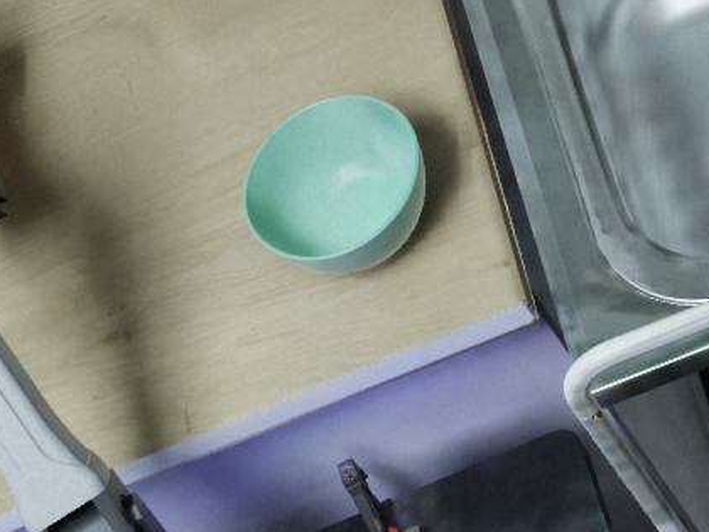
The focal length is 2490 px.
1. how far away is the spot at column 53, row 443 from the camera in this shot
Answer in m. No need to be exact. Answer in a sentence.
Relative to the camera, the spot at column 53, row 443 sits at a depth of 1.8m.
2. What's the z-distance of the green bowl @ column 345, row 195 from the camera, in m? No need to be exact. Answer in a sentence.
From the lens, the green bowl @ column 345, row 195 is about 2.0m away.
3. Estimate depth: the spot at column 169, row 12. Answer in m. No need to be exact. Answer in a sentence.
Measured from the camera, the spot at column 169, row 12 is 2.2m away.
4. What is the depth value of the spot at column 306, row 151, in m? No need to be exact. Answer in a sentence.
The depth of the spot at column 306, row 151 is 2.0m.
